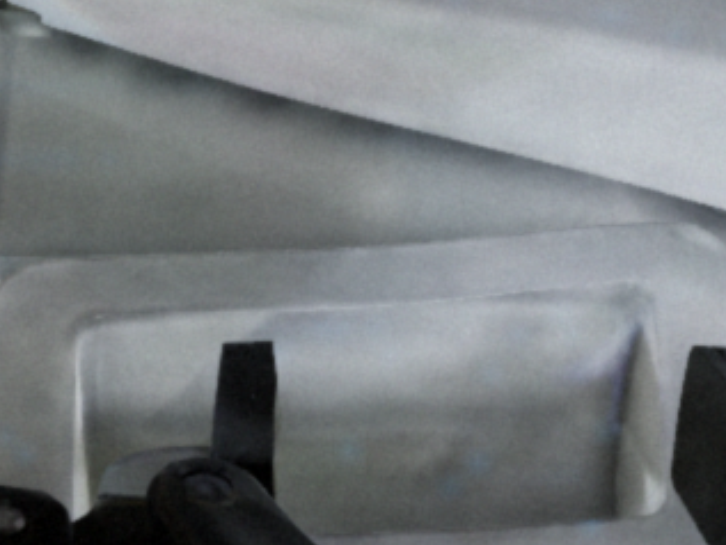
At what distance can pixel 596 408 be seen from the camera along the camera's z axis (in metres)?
0.240

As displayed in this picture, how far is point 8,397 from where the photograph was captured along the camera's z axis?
0.209 metres

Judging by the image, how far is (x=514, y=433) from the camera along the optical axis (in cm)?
23.7

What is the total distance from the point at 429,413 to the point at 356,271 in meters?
0.030

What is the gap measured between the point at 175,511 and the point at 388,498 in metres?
0.118

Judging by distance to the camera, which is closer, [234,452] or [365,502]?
[234,452]

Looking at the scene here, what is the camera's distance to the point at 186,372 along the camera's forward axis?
22.7 centimetres

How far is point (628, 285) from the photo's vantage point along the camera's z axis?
0.234 meters

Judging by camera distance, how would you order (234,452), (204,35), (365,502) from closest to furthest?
1. (234,452)
2. (365,502)
3. (204,35)

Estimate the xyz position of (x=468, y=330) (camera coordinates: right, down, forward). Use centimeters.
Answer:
(1.9, 1.1, 23.2)

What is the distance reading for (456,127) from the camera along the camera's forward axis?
258 mm

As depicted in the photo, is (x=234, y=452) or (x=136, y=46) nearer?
(x=234, y=452)

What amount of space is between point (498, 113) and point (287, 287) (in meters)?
0.059

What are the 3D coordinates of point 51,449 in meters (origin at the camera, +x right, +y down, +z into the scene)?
(-0.052, 0.029, 0.203)

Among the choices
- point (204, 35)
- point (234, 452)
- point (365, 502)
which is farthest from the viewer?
point (204, 35)

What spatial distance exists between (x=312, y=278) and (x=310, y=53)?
5.2 centimetres

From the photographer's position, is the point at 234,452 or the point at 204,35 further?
the point at 204,35

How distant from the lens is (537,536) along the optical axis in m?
0.202

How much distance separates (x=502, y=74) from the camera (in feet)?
0.803

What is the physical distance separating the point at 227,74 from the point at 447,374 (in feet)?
0.269

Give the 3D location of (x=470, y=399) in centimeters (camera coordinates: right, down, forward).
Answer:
(2.0, 2.4, 23.6)

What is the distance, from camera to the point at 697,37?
0.235 m
